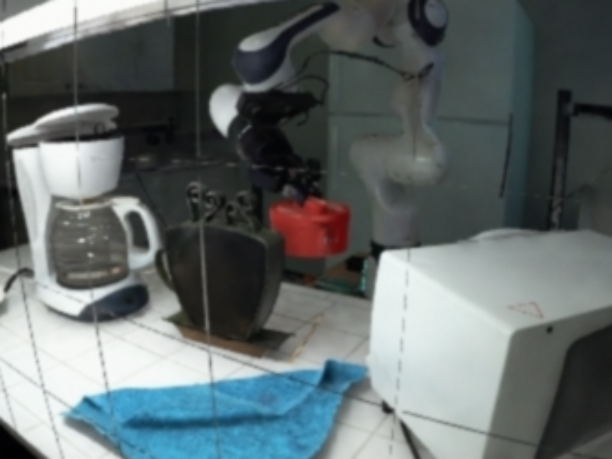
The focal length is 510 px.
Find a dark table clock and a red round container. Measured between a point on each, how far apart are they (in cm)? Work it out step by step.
Dark table clock: at (259, 248), depth ≈ 66.8 cm
Red round container: at (295, 219), depth ≈ 72.1 cm
Offset across the image ≈ 6.2 cm
Depth offset = 72.1 - 66.8 = 5.3 cm
Distance = √(offset across the image² + depth offset²) = √(6.2² + 5.3²) = 8.2 cm
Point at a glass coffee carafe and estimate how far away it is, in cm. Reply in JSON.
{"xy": [106, 239], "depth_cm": 80.6}
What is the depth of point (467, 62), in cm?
192.6
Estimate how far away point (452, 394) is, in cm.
43.0
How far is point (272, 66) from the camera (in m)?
0.841
